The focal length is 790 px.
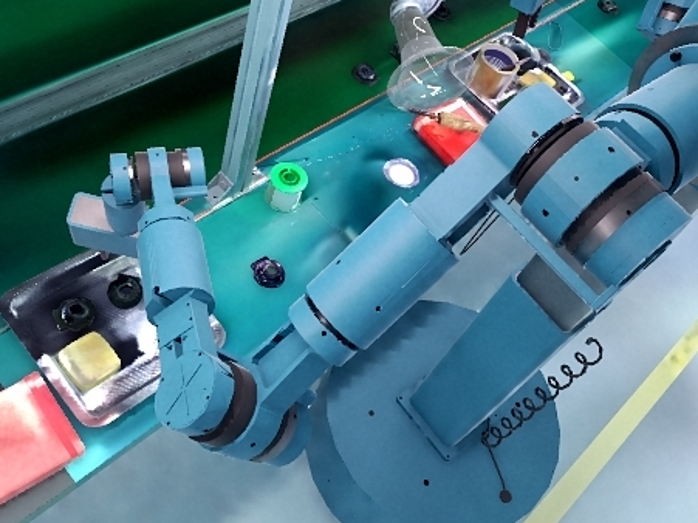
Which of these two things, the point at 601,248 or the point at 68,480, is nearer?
the point at 601,248

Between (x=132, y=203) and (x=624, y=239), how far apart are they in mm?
562

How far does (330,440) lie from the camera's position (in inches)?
66.97

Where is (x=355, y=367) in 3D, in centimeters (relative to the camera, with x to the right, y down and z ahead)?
(1.4, 23.8, 178.1)

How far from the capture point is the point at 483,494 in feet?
5.579

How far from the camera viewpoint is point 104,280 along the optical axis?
3.962 ft

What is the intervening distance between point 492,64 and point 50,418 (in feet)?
3.685

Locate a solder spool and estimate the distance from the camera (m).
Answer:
[283,184], 1.325 m

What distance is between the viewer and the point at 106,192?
0.949m

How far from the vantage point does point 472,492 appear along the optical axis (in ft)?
5.565

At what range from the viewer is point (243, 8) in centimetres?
161.6

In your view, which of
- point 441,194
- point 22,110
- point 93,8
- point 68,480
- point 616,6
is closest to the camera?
point 441,194

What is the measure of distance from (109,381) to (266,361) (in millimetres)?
457

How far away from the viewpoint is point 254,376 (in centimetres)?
75.1

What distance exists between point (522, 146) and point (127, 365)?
0.715 metres

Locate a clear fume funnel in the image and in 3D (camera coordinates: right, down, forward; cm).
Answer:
(431, 62), at (16.5, -40.0, 156.9)

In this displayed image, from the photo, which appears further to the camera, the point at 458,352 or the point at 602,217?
the point at 458,352

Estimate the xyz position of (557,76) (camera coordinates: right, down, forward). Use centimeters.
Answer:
(46.5, -41.1, 172.9)

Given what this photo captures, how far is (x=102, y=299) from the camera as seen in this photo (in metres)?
1.192

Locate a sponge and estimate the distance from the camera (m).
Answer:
(95,358), 1.126 m
